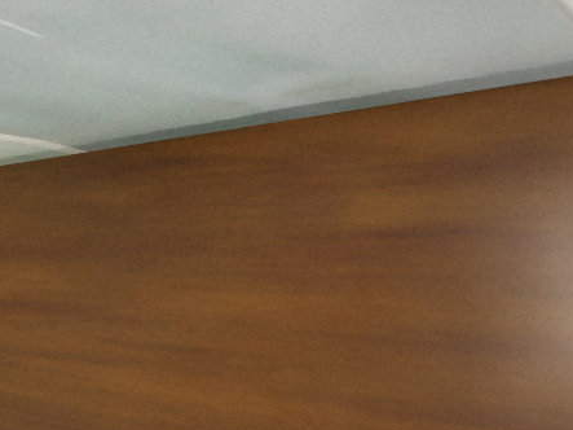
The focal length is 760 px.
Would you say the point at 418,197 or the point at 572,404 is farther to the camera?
the point at 418,197

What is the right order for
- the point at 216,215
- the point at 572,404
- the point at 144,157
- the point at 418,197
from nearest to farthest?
the point at 572,404 < the point at 418,197 < the point at 216,215 < the point at 144,157

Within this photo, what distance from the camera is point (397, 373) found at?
27.8 centimetres

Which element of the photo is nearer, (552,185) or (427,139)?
(552,185)

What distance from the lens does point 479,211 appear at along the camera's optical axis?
270 millimetres

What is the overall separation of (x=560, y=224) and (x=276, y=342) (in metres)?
0.123

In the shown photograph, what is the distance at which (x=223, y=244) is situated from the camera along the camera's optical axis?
0.336m

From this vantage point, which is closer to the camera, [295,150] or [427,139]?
[427,139]

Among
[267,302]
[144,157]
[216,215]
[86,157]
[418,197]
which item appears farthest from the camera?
[86,157]

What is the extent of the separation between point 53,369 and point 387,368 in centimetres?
19.3

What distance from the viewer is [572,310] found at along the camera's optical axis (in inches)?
9.70

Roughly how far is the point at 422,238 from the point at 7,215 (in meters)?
0.258

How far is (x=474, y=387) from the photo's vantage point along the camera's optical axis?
26.1cm

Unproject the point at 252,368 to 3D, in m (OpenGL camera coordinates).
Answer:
(-0.014, -0.065, -0.317)

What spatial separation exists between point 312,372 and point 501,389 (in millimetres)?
77

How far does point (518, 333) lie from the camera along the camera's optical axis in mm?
255

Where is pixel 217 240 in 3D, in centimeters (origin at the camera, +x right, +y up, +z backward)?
(-3.1, -1.1, -33.8)

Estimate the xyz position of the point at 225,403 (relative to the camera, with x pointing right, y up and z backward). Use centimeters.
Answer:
(-2.6, -8.1, -32.2)

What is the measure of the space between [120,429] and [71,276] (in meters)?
0.085

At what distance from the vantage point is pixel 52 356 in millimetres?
392

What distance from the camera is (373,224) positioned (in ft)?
0.964

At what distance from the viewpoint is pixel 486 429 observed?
25.6cm

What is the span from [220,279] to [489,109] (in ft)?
0.445
